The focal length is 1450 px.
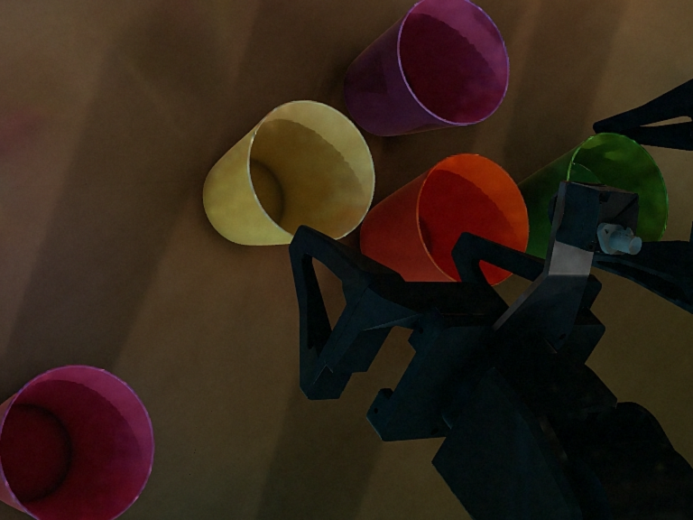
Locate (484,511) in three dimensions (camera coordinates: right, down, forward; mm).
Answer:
(56, 102, 584)

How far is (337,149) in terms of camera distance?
2.597ft

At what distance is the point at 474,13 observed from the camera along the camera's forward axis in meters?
0.834

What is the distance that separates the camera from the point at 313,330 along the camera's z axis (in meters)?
0.634

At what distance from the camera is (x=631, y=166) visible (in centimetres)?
86.9

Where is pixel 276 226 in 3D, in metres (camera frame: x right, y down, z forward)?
(-0.036, -0.017, 0.741)

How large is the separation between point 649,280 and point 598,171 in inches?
3.68

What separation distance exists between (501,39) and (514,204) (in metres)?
0.096

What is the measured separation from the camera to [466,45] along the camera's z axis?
0.854m

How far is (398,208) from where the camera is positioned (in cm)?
81.3

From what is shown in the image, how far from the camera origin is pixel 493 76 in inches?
33.15

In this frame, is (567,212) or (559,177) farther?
(559,177)

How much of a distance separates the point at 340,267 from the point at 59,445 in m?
0.220

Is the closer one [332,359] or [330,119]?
[332,359]

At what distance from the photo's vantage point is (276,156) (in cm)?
82.5

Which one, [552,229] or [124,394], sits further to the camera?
[124,394]

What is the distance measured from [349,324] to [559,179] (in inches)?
10.74
